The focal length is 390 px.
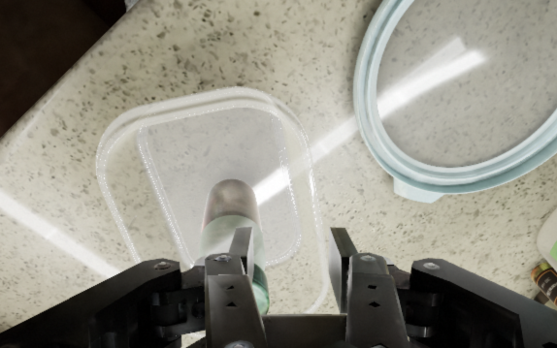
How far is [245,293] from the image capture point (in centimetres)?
9.4

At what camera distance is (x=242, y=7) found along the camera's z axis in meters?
0.246

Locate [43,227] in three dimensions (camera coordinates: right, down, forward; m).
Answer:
(-0.185, 0.042, 0.308)

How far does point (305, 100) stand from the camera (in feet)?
0.923

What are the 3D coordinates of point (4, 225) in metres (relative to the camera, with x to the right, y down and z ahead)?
(-0.212, 0.040, 0.303)

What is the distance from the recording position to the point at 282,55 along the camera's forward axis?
26.4cm

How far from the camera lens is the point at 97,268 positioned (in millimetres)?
334

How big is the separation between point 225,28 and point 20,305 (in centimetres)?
29.9

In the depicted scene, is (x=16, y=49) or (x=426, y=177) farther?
(x=16, y=49)

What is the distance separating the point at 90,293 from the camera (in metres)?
0.103

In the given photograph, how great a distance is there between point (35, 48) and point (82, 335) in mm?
661

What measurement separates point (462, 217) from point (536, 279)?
11.8cm

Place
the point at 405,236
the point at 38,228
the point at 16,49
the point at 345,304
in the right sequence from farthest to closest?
the point at 16,49 → the point at 405,236 → the point at 38,228 → the point at 345,304

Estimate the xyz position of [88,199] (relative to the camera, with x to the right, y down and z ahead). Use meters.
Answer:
(-0.145, 0.019, 0.300)

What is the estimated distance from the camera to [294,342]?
0.085 meters

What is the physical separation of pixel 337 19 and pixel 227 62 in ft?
0.253

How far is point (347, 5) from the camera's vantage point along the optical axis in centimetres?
25.3

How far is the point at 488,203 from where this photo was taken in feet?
1.142

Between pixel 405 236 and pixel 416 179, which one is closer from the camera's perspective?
pixel 416 179

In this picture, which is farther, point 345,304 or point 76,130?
point 76,130

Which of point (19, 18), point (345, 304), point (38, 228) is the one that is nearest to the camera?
point (345, 304)

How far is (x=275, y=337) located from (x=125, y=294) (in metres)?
0.043

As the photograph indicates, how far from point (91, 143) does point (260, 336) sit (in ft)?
0.809
